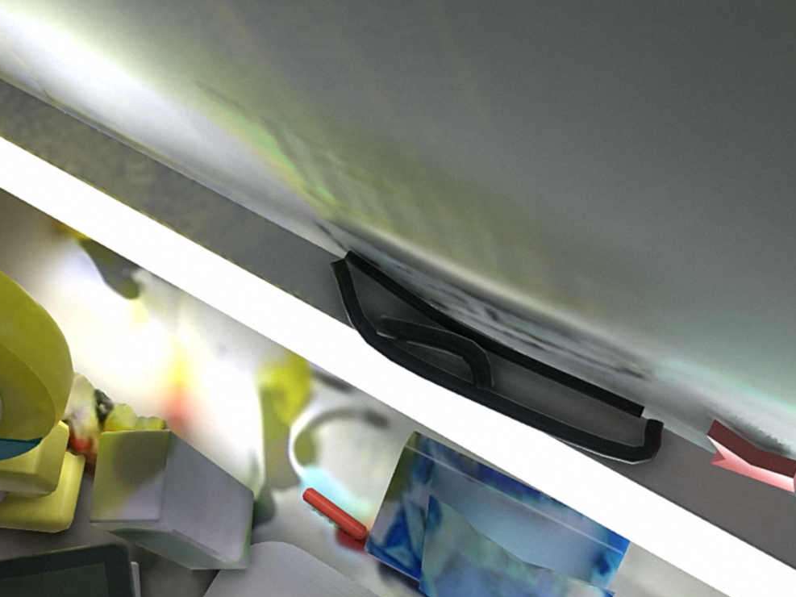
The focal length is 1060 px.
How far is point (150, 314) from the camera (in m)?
0.77
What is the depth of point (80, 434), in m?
0.70
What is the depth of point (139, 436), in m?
0.58
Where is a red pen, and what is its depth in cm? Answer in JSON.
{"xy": [349, 526], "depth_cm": 69.1}
